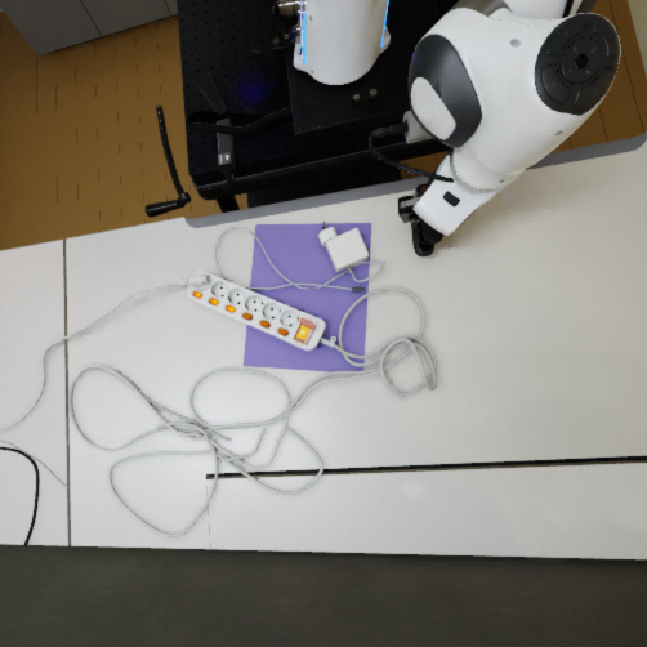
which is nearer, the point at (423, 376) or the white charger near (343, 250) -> the point at (423, 376)
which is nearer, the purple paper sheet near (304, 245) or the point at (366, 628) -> the point at (366, 628)
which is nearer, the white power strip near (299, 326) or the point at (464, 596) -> the point at (464, 596)
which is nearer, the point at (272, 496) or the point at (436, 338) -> the point at (272, 496)
